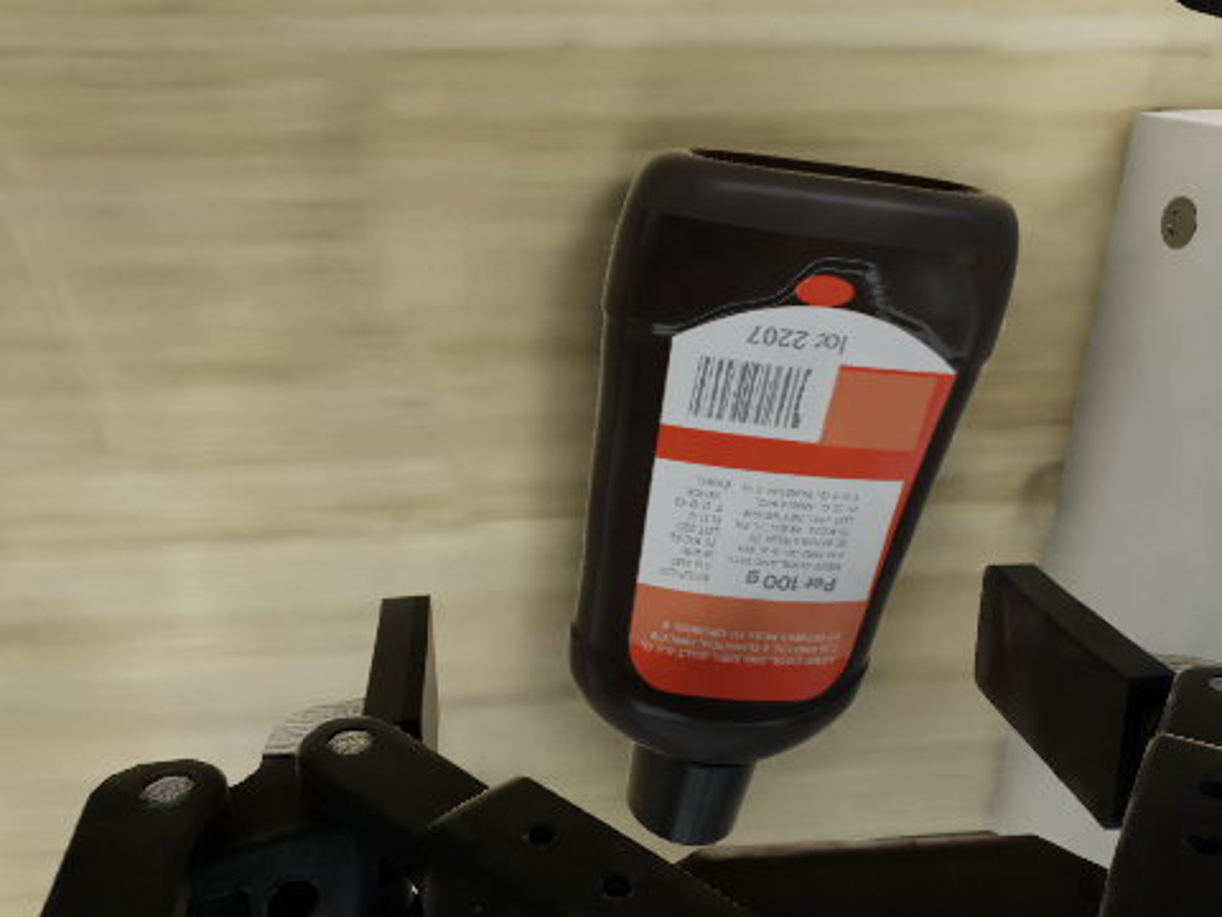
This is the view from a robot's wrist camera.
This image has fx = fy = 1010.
Operator: Quick check: width of the dark bottle at 701,599? (Unit: metres) Digits only.
Robot: 0.072
Operator: please estimate depth for the dark bottle at 701,599
(Unit: metres) Digits only.
Robot: 0.215
